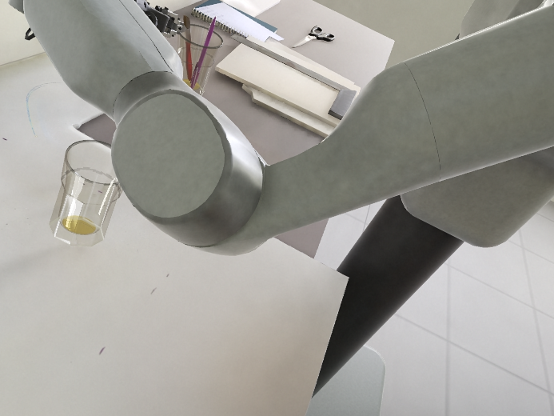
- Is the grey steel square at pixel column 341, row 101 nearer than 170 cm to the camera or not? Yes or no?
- Yes.
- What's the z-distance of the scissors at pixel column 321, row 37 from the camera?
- ~135.8 cm.
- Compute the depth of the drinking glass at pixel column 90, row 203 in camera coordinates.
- ~51.7 cm.
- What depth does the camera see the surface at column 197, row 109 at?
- ~28.9 cm.
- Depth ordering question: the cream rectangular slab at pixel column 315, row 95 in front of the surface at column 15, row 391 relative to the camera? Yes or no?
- No.
